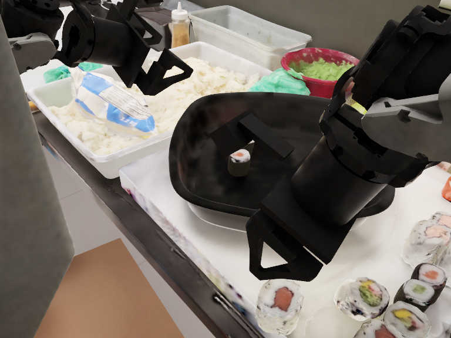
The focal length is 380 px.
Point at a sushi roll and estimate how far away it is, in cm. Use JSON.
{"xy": [286, 303], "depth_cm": 37.6}
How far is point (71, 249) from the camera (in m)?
0.179
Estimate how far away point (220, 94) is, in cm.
66.7
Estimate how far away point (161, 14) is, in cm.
109.8
